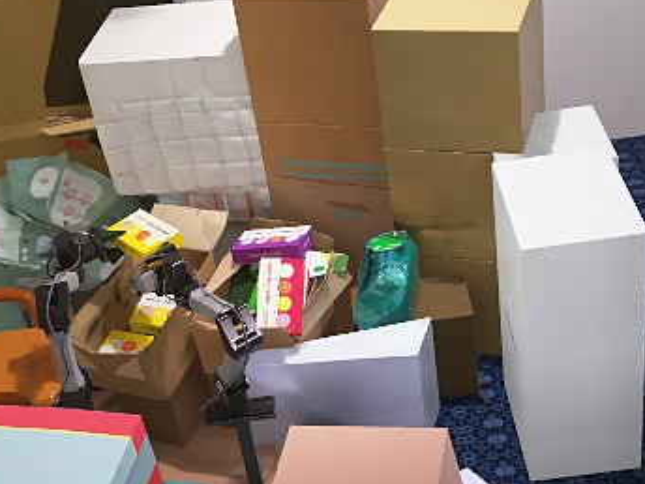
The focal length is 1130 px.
measured depth of the open carton @ [323, 304]: 3.49 m
depth to the yellow product box @ [143, 244]: 3.40 m
the surface at [227, 47] distance from lens: 3.50 m
farther from lens, the surface at [576, 317] or the surface at [25, 338]: The surface at [25, 338]
measured depth of the surface at [330, 389]: 3.43 m
measured depth of the surface at [529, 263]: 2.90 m
viewer distance to the surface at [175, 312]: 3.44 m
